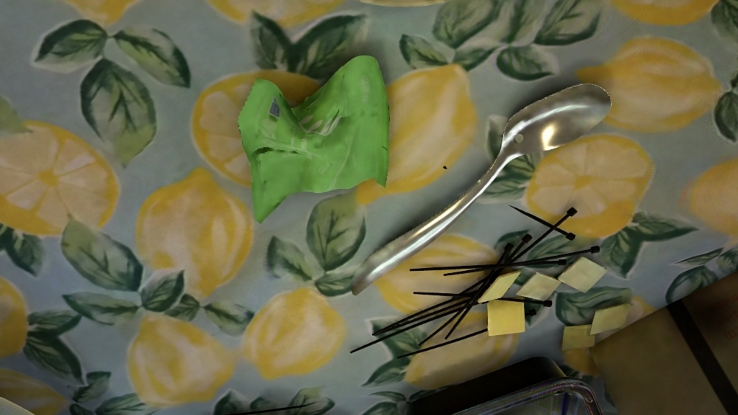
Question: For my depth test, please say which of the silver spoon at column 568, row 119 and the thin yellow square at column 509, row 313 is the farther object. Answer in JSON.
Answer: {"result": "thin yellow square"}

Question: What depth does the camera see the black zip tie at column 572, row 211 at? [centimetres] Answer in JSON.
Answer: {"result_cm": 48.7}

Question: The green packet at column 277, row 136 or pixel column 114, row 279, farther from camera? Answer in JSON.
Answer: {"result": "pixel column 114, row 279"}

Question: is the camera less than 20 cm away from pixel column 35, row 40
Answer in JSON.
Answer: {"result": false}

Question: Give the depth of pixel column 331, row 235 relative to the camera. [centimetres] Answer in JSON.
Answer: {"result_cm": 48.0}

